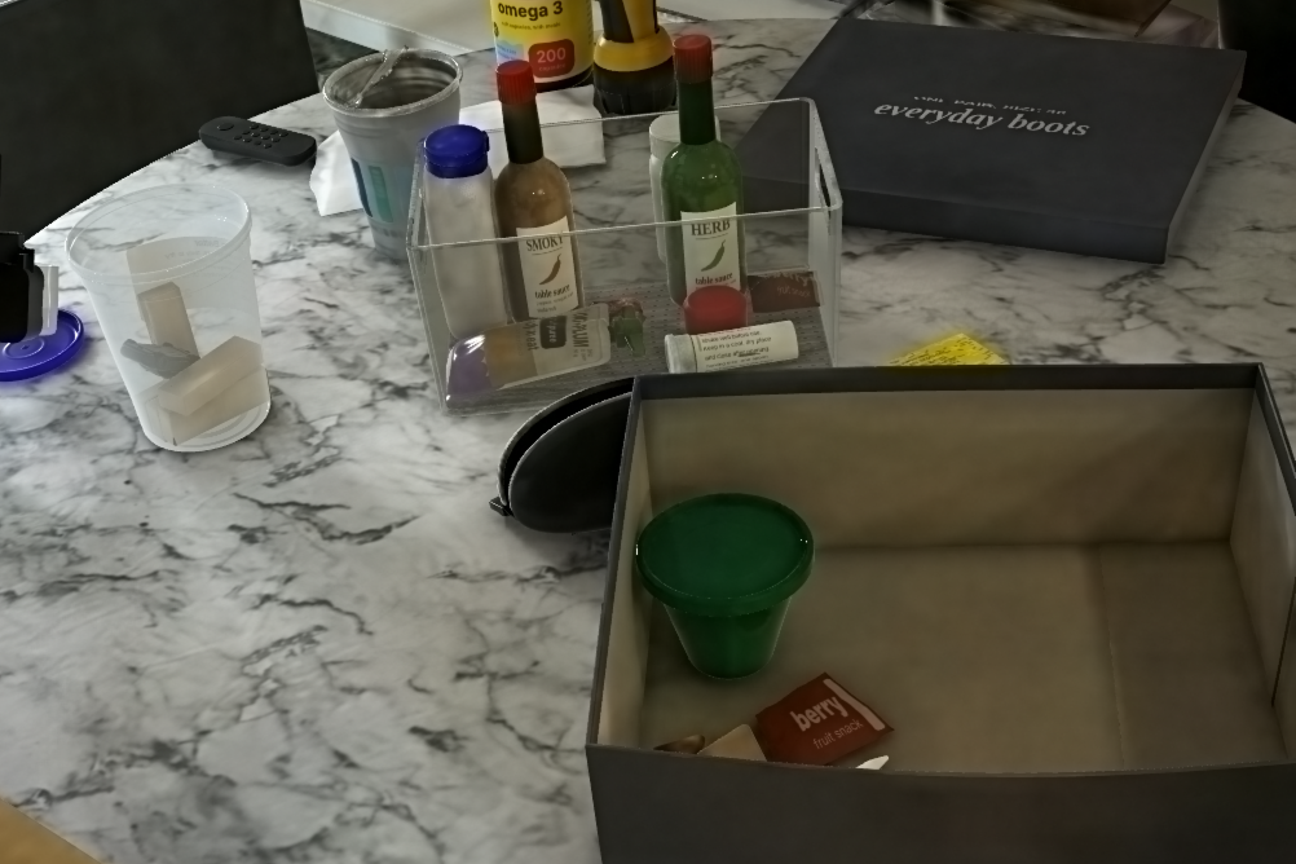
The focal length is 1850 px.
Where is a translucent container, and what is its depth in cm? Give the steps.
Position in the image: (142, 282)
Edge pixels: (153, 186), (180, 451)
Apparent span = √((180 − 153)² + (451 − 186)²) = 266 px
Real span ≈ 16.8 cm
Depth = focal length × real span / apparent span = 1850 × 16.8 / 266 = 116.8 cm
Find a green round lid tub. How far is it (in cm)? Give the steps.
Position in the image: (732, 538)
Edge pixels: (637, 539), (787, 609)
Apparent span = √((787 − 637)² + (609 − 539)²) = 166 px
Real span ≈ 8.2 cm
Depth = focal length × real span / apparent span = 1850 × 8.2 / 166 = 91.4 cm
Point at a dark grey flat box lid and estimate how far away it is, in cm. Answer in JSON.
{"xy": [933, 93], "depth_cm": 136.5}
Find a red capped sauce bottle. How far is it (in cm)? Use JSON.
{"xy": [537, 199], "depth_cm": 116.3}
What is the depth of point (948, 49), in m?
1.419
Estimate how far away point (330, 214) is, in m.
1.409
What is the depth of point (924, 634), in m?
0.953
